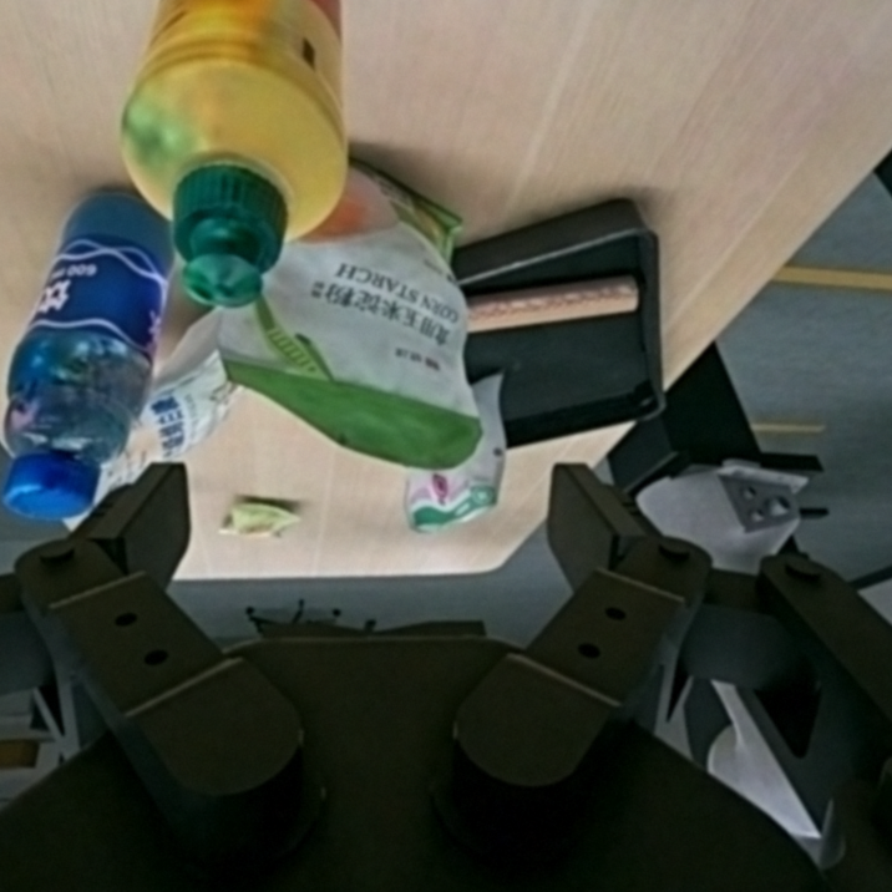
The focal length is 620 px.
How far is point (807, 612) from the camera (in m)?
0.090
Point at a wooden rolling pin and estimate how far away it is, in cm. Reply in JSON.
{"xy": [507, 310], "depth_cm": 48.8}
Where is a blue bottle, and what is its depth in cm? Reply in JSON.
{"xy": [100, 292], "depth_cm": 35.2}
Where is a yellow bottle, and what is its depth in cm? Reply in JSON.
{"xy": [203, 86], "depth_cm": 14.9}
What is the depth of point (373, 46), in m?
0.337
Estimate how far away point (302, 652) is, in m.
0.081
